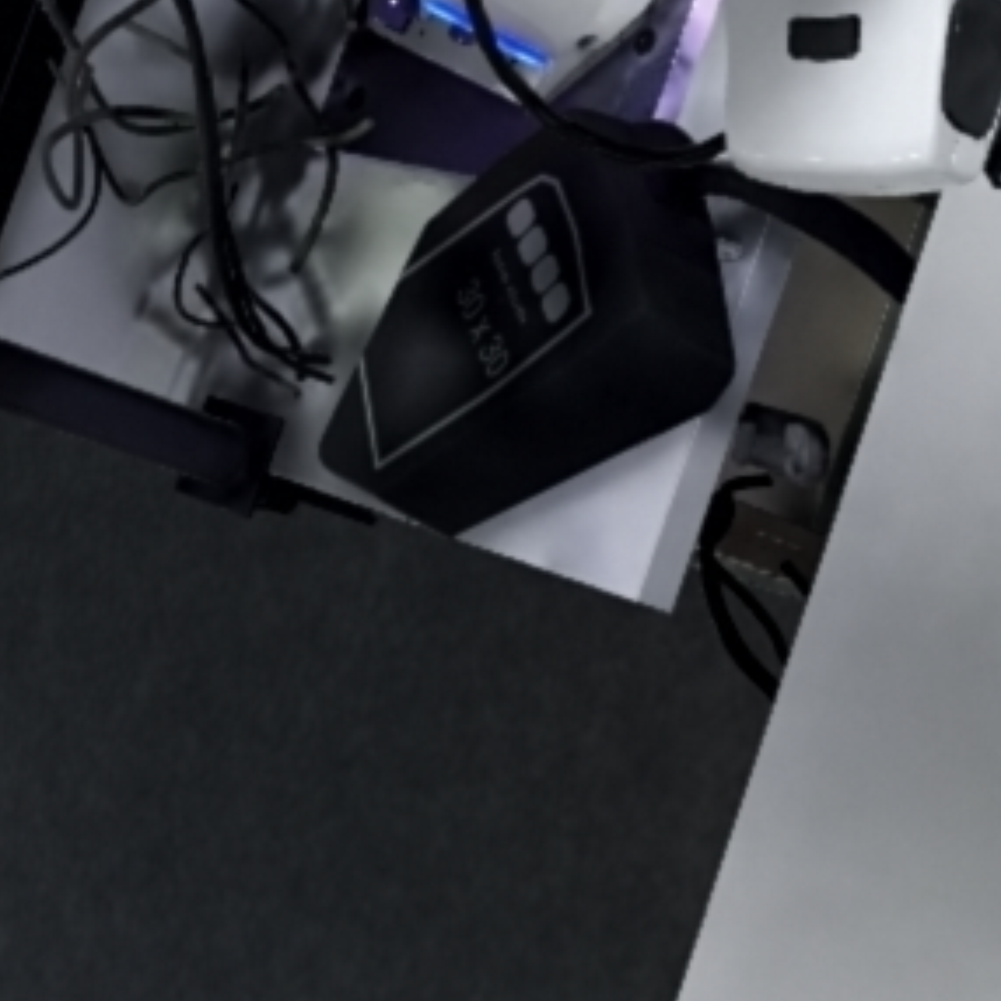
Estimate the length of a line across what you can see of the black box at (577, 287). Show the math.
Real size ~ 14.9 cm
Edge pixels: (504, 155), (658, 433)
Apparent size = sqrt((658 - 504)**2 + (433 - 155)**2) = 318 px
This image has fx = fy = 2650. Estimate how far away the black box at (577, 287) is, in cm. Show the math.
Distance = focal length * real size / apparent size = 2650 * 14.9 / 318 = 124.2 cm
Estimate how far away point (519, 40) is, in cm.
125.6
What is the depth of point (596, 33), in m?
1.256
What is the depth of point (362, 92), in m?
1.395
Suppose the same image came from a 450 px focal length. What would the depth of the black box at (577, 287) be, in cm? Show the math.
Distance = focal length * real size / apparent size = 450 * 14.9 / 318 = 21.1 cm
